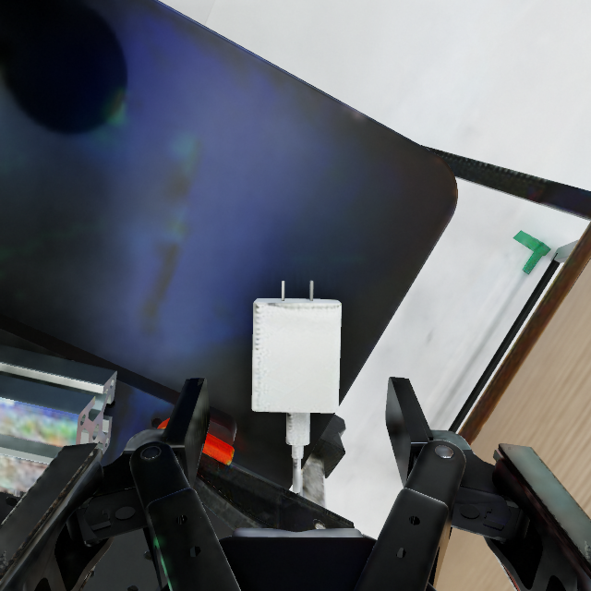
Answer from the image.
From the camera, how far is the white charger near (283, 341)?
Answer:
189 millimeters
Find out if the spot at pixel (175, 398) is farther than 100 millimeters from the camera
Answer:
yes
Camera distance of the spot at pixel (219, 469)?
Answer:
212 millimeters
